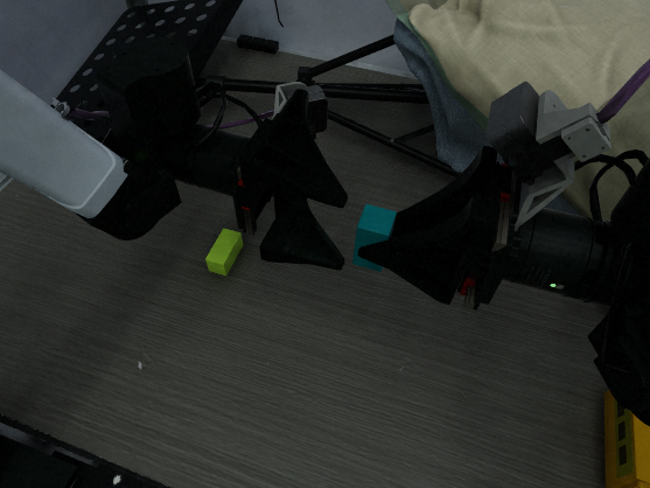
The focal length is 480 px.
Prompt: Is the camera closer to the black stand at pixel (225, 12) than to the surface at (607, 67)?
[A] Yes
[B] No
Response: [B]

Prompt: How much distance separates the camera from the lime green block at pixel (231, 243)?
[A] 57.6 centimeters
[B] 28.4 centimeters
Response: [A]

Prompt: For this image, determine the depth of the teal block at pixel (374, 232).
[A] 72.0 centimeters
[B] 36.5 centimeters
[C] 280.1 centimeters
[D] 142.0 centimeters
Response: [B]

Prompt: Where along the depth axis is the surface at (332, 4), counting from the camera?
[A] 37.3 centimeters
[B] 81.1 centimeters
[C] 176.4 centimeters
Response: [B]

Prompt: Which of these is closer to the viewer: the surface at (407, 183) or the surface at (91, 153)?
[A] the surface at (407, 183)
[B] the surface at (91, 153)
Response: [B]

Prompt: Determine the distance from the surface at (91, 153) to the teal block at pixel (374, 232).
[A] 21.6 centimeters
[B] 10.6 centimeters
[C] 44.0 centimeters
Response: [A]

